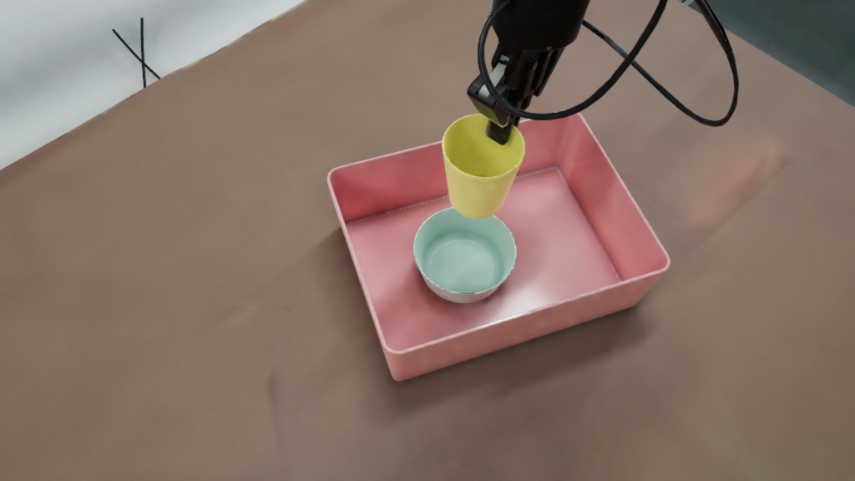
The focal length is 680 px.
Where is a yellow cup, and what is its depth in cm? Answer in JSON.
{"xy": [469, 191], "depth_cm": 63.2}
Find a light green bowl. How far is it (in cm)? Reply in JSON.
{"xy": [482, 265], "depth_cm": 83.1}
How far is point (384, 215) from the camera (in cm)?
87.0
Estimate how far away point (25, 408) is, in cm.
72.8
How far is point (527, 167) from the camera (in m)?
0.902
